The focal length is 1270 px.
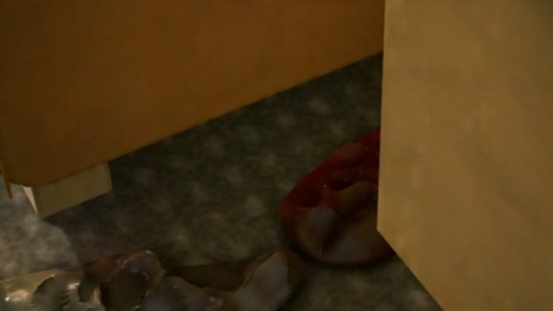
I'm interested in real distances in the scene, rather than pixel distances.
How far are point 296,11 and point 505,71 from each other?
0.222m

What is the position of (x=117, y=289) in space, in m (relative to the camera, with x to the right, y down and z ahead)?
(-0.094, 0.079, 0.747)

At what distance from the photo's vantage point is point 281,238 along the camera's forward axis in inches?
30.40

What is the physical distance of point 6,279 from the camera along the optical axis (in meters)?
0.760

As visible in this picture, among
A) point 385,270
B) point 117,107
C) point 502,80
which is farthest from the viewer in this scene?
point 385,270

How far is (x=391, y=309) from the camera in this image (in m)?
0.735

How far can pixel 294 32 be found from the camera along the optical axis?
0.693 meters

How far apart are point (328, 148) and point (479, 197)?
28.3 cm

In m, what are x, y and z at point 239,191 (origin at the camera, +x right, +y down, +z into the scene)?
(-0.023, 0.023, 0.798)

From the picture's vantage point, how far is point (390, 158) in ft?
1.998

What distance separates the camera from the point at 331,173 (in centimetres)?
79.9

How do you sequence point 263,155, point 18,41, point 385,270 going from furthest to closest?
1. point 263,155
2. point 385,270
3. point 18,41

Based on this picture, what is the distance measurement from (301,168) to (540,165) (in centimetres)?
33.5

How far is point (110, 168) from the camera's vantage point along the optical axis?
81.4 centimetres

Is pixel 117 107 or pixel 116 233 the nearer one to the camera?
pixel 117 107

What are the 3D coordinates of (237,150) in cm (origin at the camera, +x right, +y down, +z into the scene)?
(-2.5, -0.3, 82.0)

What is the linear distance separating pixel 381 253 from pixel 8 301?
0.220 meters

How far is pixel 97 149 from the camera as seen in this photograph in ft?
2.225

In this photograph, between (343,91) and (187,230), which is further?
(343,91)

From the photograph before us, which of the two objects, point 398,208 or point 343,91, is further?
point 343,91

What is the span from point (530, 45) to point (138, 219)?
1.258ft

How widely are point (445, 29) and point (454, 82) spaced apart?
0.024 m

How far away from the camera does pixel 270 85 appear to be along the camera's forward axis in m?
0.713
